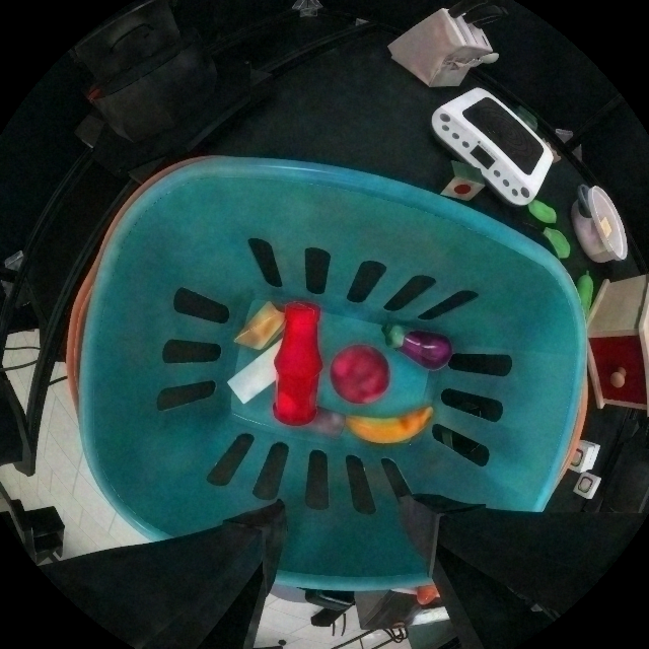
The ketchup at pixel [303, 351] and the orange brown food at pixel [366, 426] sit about 0.091 m from each other.
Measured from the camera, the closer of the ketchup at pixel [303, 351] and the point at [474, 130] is the ketchup at pixel [303, 351].
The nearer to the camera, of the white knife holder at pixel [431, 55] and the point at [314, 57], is the white knife holder at pixel [431, 55].
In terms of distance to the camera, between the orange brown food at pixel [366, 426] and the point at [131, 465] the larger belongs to the orange brown food at pixel [366, 426].
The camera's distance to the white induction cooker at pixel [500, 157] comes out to 0.204 m.
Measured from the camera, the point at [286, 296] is 0.210 m away.
